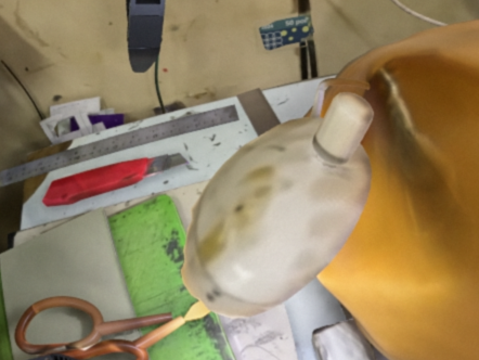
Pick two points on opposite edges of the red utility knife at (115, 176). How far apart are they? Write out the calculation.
Actual span ≈ 16.7 cm
Endpoints: (43, 198), (183, 156)
Span in pixels = sqrt((183 - 43)^2 + (198 - 156)^2) = 146 px
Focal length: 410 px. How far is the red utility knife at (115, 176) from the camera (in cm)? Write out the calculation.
Distance = focal length * actual span / span in pixels = 410 * 16.7 / 146 = 46.9 cm
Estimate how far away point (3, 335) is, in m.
0.363
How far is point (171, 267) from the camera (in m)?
0.364
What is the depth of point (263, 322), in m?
0.339
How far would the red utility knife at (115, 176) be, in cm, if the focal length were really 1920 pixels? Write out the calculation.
Distance = focal length * actual span / span in pixels = 1920 * 16.7 / 146 = 219.6 cm
